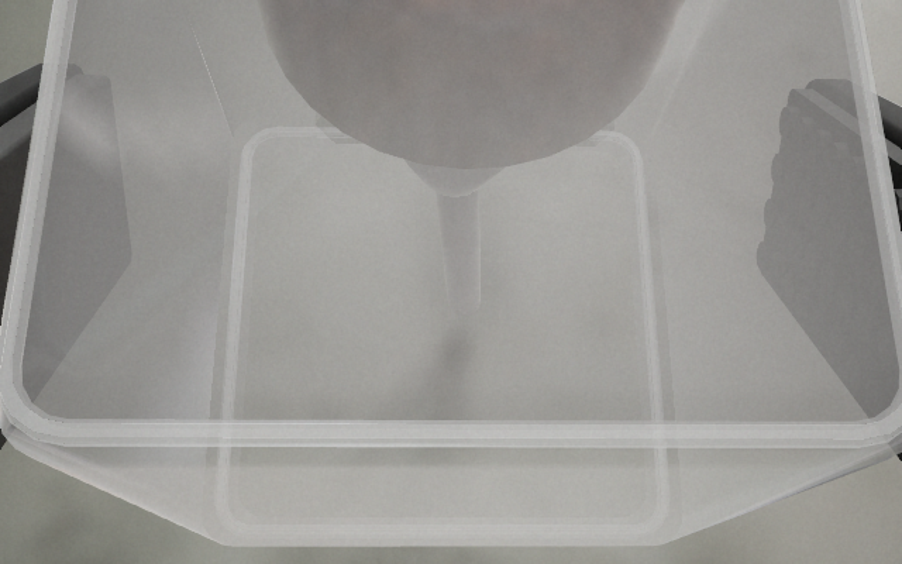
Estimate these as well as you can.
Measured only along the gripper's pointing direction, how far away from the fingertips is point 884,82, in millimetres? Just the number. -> 50
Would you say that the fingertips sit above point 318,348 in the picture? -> yes
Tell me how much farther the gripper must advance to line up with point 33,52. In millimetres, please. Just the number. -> 52
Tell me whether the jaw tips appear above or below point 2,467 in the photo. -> above
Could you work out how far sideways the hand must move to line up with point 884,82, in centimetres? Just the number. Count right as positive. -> 7.2
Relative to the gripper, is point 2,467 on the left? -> yes
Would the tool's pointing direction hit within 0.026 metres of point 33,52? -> no
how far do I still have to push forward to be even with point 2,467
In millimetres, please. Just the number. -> 6
